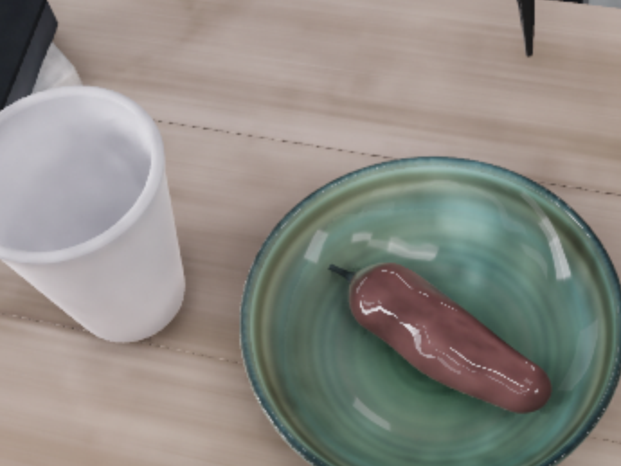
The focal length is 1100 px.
Taking depth into account, what's the distance between the white cup at column 18, row 193 and the red pepper at column 481, row 369?
a. 262 mm b. 151 mm c. 453 mm d. 783 mm
a
Need depth of the red pepper at column 481, row 369 from the camera.
a. 2710 mm b. 1233 mm c. 561 mm d. 5960 mm
c
How far back is the spot at pixel column 537, row 168 relative to the spot at pixel column 337, row 459, as seen by the camera?
a. 25 mm b. 254 mm c. 118 mm d. 55 mm
c
Compute the depth of the white cup at column 18, row 193 in camera coordinates.
a. 2863 mm b. 6264 mm c. 1308 mm d. 598 mm
d
